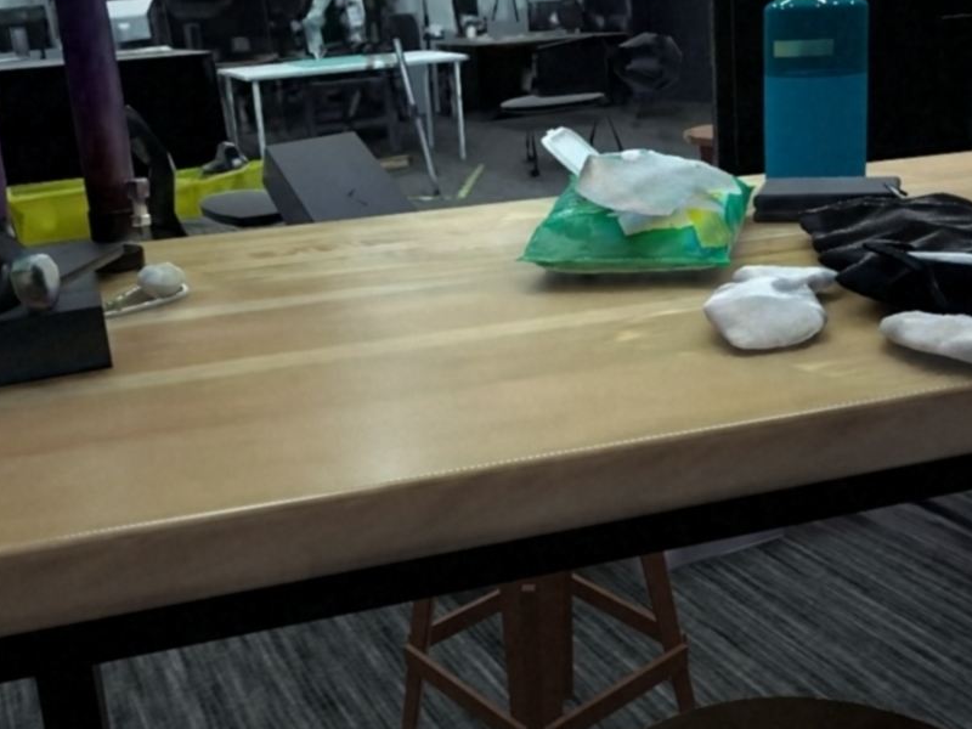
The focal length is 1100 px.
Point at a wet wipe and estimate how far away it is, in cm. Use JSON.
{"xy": [657, 191], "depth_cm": 76.0}
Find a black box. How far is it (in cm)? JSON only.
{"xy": [24, 335], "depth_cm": 62.5}
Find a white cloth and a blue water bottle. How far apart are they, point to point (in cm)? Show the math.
White cloth: pixel (780, 318), depth ≈ 61.8 cm
Blue water bottle: pixel (815, 128), depth ≈ 98.3 cm
Difference in the image plane ≈ 19.0 cm
Depth difference = 98.3 - 61.8 = 36.5 cm
Total distance = √(difference in the image plane² + depth difference²) = √(19.0² + 36.5²) = 41.1 cm
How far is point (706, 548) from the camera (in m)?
2.239
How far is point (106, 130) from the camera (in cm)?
86.7
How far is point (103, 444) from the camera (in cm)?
53.5
